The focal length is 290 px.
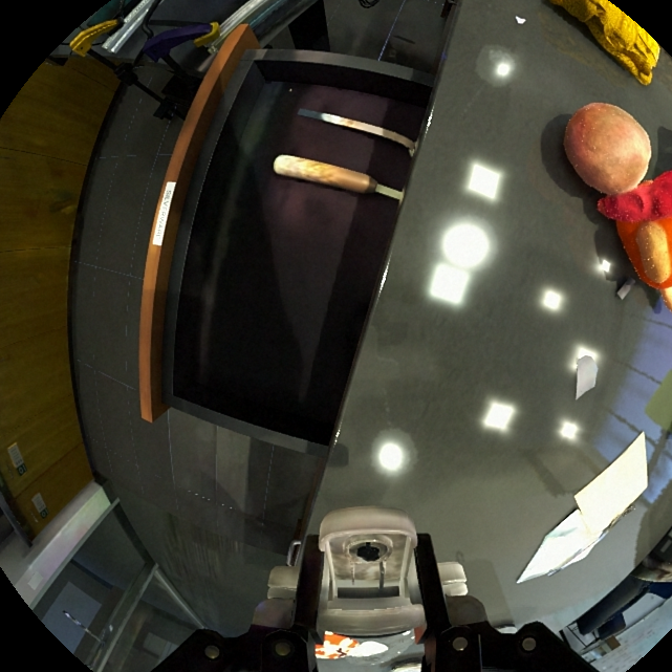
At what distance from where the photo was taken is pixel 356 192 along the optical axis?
0.300m

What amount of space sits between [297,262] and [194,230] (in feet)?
0.409

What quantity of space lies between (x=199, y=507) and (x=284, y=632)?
198.2cm

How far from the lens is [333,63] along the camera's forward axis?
219 mm

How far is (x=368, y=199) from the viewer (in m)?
0.301

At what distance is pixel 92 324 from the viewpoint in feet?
4.178

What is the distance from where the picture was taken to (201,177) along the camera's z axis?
26.2 centimetres

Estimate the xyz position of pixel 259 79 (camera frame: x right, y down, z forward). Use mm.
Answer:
(-103, -318, 256)

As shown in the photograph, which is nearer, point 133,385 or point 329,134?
point 329,134

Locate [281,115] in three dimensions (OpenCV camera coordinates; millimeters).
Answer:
(-72, -269, 283)

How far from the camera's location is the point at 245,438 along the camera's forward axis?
132.3cm

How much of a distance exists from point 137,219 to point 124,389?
0.916m

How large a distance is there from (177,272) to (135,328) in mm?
1276

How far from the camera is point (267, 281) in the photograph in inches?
13.13

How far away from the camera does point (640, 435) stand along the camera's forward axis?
8.28 inches

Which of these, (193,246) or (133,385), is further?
(133,385)
